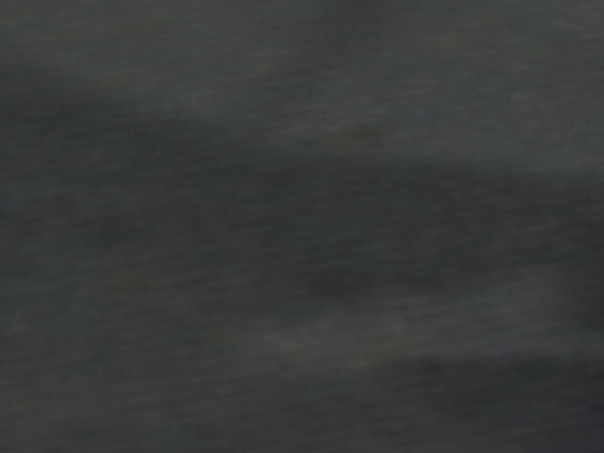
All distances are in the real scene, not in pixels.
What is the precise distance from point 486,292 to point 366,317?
0.78 inches

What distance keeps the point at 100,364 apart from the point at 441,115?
0.104 meters

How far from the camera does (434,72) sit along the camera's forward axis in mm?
683

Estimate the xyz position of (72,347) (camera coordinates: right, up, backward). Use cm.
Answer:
(-3.1, -1.7, -58.8)

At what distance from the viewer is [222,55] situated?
68.7 centimetres

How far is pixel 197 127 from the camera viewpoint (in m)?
0.660

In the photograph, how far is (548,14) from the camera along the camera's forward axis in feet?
2.324

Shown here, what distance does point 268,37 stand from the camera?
0.695 m

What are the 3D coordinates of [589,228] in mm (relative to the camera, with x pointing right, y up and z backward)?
(42, 0, -630)

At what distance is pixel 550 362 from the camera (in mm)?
588

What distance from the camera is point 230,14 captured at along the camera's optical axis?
2.309 feet

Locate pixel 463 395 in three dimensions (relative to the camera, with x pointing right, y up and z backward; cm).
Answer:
(2.2, -2.3, -57.8)

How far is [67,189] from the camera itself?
637 mm

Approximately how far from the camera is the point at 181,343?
59.0 cm
